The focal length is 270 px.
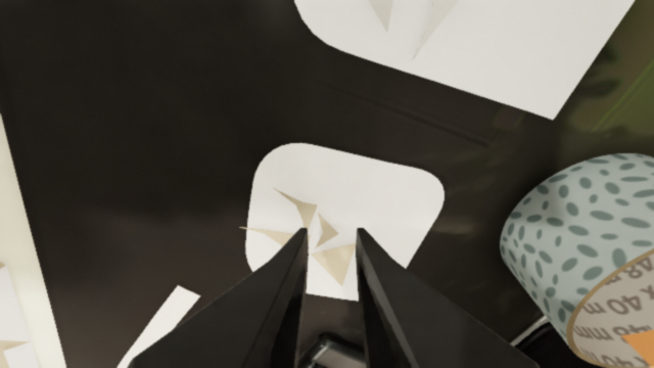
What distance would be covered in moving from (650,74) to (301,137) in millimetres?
128

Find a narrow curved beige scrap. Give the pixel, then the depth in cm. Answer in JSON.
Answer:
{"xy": [302, 208], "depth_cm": 12.0}

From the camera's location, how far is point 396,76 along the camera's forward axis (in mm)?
96

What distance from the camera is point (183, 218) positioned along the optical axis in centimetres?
12.9

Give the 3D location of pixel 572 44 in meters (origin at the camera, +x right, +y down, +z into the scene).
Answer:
(0.083, -0.047, 0.090)

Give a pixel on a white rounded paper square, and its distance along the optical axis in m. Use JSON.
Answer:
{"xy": [339, 188], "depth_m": 0.118}

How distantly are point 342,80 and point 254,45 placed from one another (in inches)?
1.29

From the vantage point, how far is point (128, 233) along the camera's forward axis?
0.440 ft

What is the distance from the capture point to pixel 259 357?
0.048m

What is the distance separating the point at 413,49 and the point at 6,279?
0.246m

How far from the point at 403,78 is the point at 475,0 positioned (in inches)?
1.19

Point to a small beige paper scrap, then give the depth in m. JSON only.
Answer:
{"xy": [325, 236], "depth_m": 0.128}

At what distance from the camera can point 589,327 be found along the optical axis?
0.397ft

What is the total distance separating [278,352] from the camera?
0.285ft

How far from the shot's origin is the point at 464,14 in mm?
86

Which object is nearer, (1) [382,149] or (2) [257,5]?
(2) [257,5]

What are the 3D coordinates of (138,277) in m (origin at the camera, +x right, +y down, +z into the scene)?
(-0.106, 0.053, 0.149)

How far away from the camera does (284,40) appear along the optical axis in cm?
9.1
